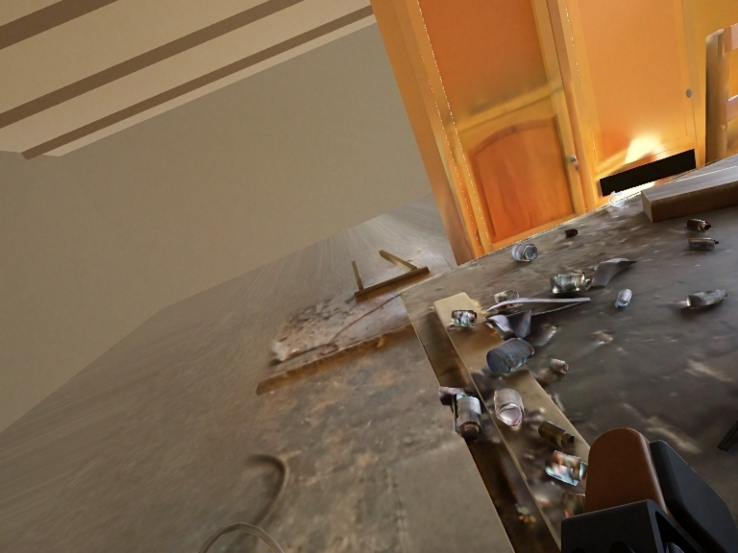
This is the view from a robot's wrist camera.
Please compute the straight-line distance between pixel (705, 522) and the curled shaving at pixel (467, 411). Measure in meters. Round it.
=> They're about 0.2 metres apart.
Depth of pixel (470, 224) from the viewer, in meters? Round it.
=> 1.5 metres.
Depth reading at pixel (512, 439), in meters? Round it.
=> Somewhere near 0.2 metres.
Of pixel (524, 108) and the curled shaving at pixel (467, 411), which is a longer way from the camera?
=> pixel (524, 108)
